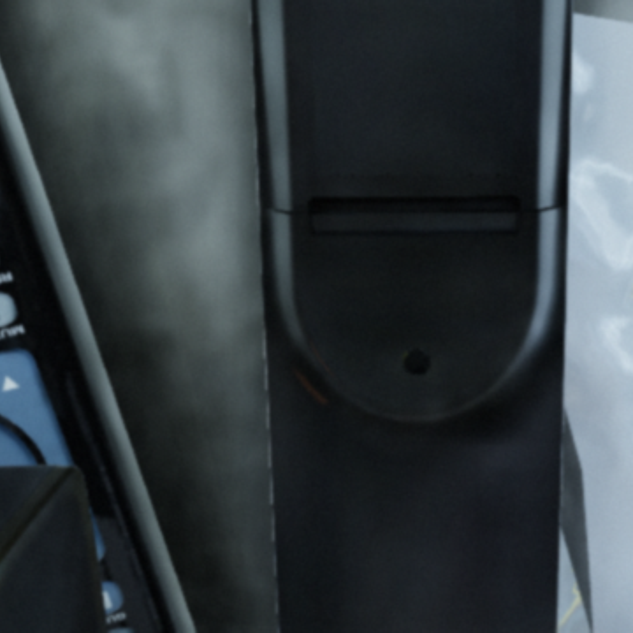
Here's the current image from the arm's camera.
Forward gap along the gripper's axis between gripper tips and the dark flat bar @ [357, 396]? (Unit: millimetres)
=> ~53 mm
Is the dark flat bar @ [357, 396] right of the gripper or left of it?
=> left
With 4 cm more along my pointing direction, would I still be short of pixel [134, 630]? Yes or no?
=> yes
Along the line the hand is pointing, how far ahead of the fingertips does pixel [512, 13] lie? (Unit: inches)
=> ~2.3 in
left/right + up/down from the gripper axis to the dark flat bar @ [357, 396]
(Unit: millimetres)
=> left 20 mm, down 12 mm
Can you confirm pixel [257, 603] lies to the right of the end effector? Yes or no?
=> no
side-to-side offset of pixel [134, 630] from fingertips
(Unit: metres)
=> left 0.061 m
